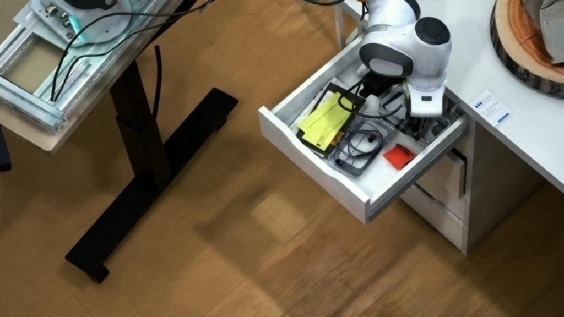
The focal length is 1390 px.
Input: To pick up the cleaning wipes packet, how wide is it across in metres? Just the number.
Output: 0.07
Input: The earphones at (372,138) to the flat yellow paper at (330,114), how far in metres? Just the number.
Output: 0.11
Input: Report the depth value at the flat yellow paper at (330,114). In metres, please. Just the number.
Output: 3.06
